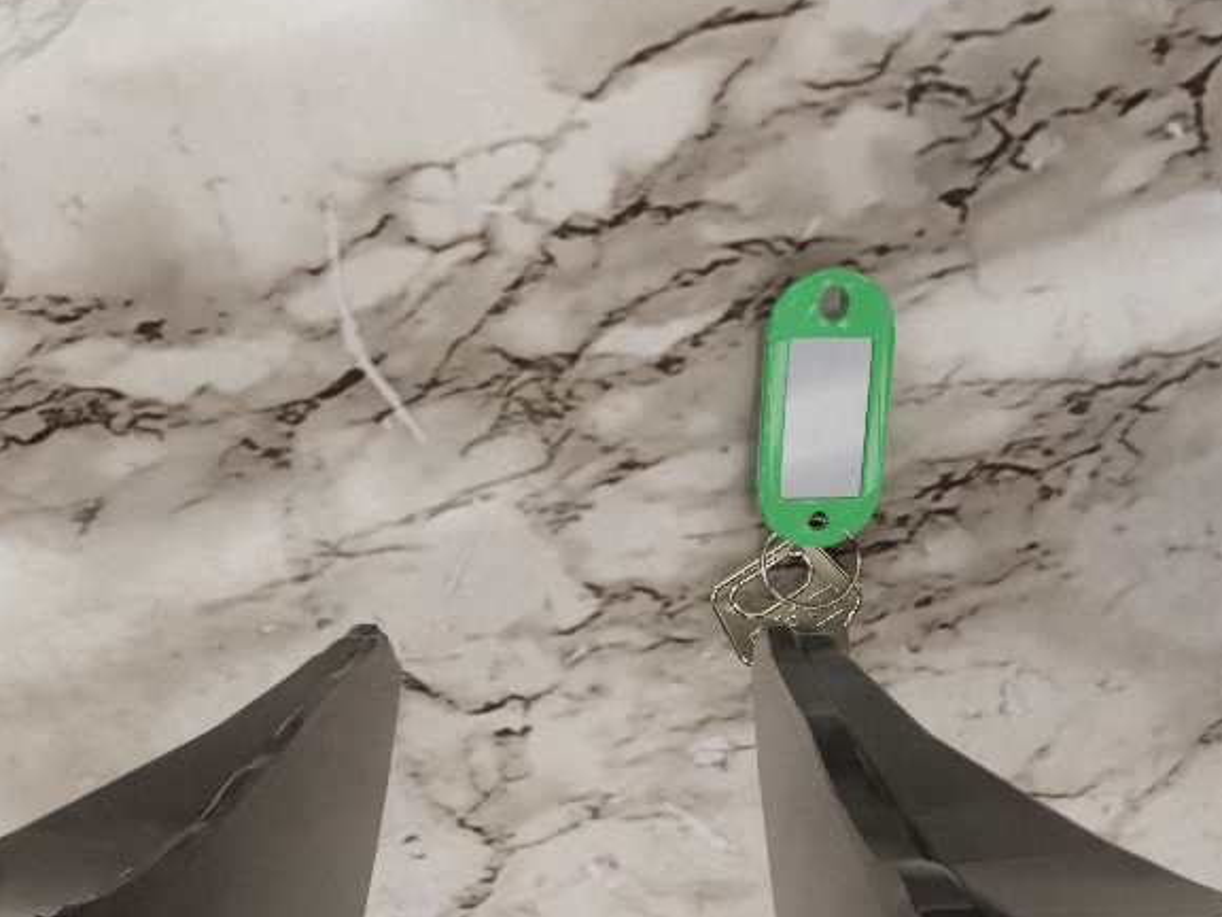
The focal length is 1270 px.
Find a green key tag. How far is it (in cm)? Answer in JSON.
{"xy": [834, 393], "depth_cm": 21.7}
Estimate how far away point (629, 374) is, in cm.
21.8
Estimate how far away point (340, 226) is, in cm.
20.5
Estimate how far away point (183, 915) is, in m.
0.08
